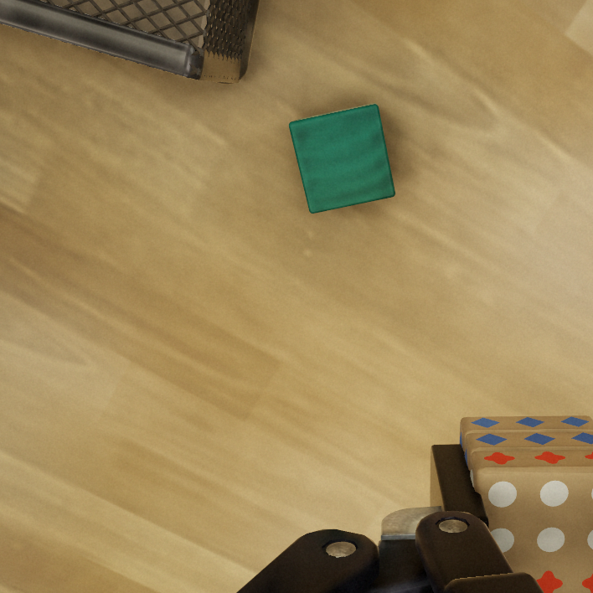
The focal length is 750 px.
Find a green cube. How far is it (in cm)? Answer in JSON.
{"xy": [325, 157], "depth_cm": 21.1}
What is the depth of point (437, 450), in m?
0.16
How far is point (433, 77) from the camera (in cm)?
22.8
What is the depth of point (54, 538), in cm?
28.2
